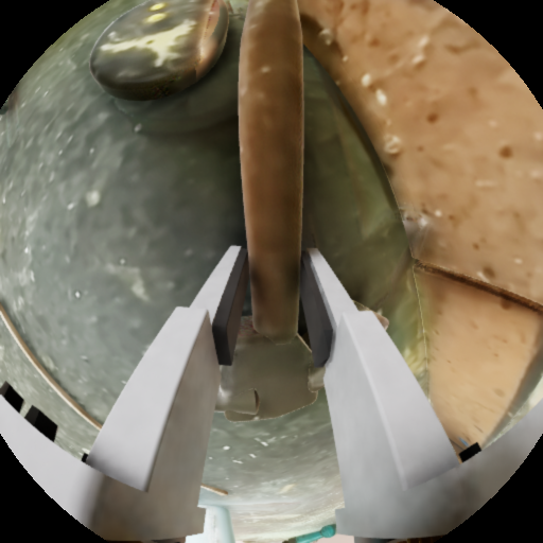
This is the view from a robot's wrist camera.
Straight-line distance, the thin pale wooden stick near (89, 417) to the dark rounded disc near (153, 70): 20 centimetres.
The 3D distance between the point at (448, 347) and the point at (159, 90) comes to 22 centimetres.
Measured from the camera, the dark rounded disc near (153, 70) is 5 centimetres away.
The distance from the camera to the thin pale wooden stick near (89, 417) is 9 centimetres.
The depth at the point at (401, 162) is 8 centimetres.
